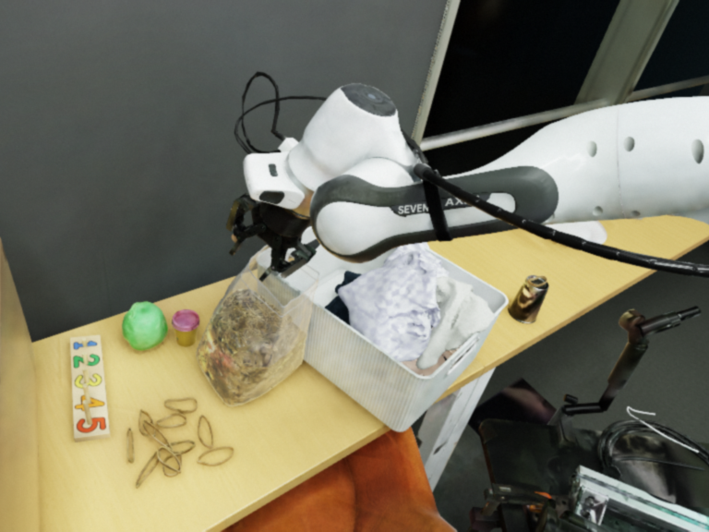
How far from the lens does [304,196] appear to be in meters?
0.693

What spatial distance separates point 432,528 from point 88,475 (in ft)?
1.674

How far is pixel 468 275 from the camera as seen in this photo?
3.400 ft

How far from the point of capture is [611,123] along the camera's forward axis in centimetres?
50.8

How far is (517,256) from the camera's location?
55.49 inches

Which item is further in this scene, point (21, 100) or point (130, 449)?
point (130, 449)

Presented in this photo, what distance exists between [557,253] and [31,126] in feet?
4.018

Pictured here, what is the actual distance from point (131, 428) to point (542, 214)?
0.682m

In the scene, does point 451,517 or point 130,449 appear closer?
point 130,449

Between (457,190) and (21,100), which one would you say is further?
(21,100)

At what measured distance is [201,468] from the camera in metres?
0.803

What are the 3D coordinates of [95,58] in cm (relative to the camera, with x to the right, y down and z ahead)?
(-37.1, -29.7, 75.7)

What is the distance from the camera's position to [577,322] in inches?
96.44

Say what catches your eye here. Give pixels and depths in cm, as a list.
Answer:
- crumpled white cloth (462, 321): 91.7 cm
- wooden peg board (90, 382): 86.4 cm
- green ball (153, 331): 92.6 cm

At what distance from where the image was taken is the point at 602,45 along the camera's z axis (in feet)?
6.329

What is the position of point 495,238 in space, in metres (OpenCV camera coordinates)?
(0.370, -0.072, 1.456)

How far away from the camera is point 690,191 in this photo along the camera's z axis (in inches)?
19.19

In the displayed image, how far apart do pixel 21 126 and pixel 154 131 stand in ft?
0.651
